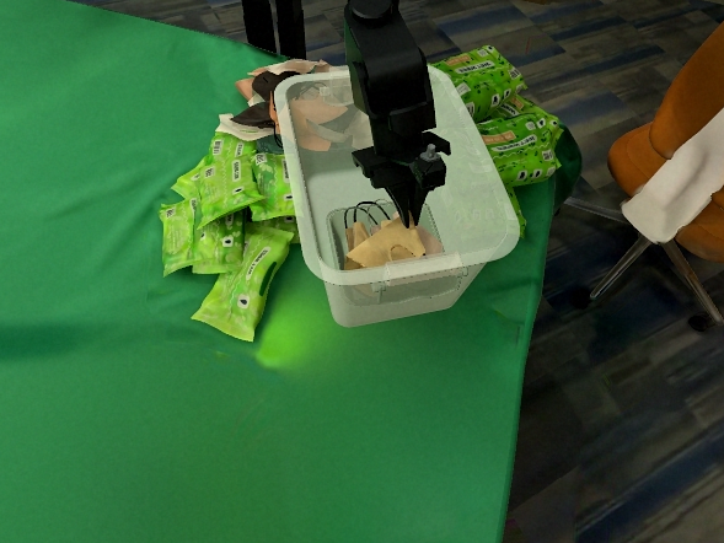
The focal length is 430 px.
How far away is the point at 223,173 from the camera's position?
63.5 centimetres

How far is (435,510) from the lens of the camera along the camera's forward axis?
497 millimetres

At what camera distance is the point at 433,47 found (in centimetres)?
212.8

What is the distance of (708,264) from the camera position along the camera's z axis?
1579 millimetres

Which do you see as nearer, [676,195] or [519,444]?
[676,195]

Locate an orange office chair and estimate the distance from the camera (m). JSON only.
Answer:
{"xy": [713, 173], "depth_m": 1.014}

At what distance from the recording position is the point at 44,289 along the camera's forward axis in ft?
1.99

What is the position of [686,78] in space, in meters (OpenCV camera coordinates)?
(0.805, -0.480, 1.060)

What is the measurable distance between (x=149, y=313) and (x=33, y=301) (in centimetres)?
15.7

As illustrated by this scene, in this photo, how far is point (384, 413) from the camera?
54.7 centimetres

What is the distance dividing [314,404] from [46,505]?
0.31 meters

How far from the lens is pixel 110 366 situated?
55.9 centimetres

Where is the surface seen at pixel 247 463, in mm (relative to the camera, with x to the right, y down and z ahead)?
(-134, 225, 512)

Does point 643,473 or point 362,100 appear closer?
point 362,100

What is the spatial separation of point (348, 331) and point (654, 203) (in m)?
1.03

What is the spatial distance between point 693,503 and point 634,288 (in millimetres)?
670

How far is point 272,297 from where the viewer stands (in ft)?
2.02

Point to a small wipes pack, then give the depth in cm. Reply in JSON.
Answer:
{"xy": [218, 193], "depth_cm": 60.8}

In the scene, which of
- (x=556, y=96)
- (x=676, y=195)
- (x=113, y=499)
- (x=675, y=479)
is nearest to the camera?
(x=113, y=499)
